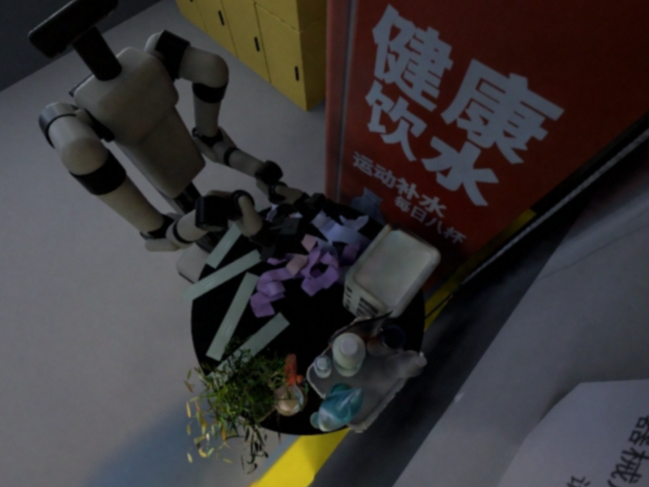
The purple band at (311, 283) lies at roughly 114.6 cm from the camera.
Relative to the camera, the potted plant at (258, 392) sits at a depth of 83.5 cm.
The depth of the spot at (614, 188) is 68.8 cm.
